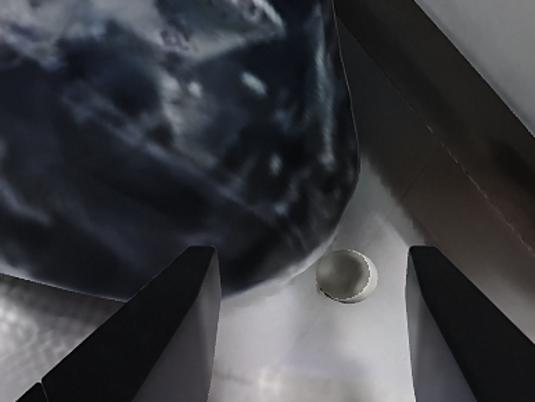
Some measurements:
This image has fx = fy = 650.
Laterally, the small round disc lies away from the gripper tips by 0.8 centimetres to the right.
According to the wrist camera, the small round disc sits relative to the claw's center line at 3.7 centimetres down.
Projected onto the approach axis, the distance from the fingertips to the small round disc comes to 4.4 centimetres.
